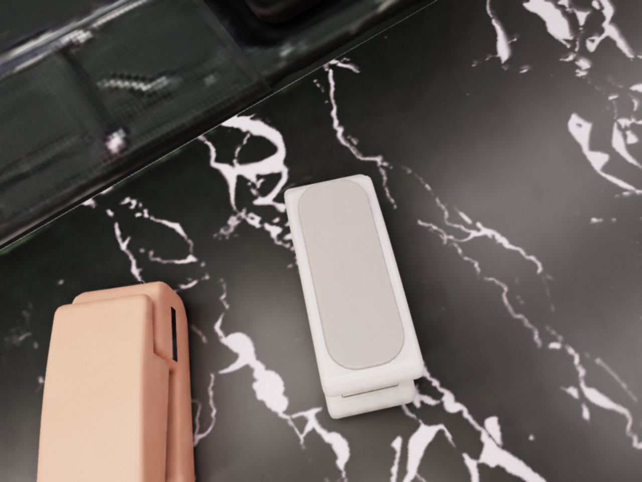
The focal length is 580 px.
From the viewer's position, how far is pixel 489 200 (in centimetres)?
19.4

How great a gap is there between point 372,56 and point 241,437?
143mm

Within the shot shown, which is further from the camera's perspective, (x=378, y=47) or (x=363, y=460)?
(x=378, y=47)

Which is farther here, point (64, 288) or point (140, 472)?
point (64, 288)

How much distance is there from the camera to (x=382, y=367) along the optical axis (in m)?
0.131

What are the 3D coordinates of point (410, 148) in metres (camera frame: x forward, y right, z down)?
(0.203, 0.031, -0.032)

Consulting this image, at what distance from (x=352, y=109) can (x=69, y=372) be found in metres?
0.129

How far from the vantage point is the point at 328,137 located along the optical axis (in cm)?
20.6

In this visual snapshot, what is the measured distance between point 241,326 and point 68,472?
0.068 m

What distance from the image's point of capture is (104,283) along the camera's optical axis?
19.0 centimetres

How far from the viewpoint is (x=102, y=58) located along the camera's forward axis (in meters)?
0.230

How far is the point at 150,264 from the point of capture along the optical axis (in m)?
0.192

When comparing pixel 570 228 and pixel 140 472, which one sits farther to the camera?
pixel 570 228

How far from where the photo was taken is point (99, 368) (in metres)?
0.137

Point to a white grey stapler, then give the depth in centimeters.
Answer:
(365, 331), 13.4 centimeters

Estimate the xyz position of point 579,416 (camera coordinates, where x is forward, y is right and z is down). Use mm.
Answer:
(166, 75, 51)

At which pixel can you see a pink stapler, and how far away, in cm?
[103, 363], 13.7 cm

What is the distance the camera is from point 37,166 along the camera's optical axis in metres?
0.213
